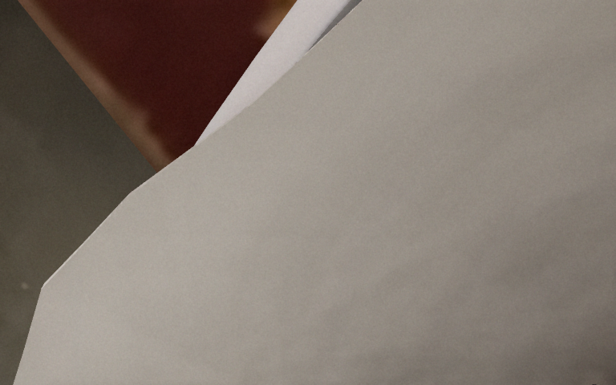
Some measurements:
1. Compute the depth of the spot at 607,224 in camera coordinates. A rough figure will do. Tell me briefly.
Maybe 3 inches.
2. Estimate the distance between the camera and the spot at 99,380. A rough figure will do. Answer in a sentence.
Its depth is about 3 inches.
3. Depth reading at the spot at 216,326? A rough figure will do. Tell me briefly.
Looks like 3 inches.
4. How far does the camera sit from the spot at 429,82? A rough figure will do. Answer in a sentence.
It's 3 inches away.
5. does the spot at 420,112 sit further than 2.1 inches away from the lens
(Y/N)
Y
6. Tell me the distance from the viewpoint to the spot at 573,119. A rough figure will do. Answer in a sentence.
The depth is 3 inches.
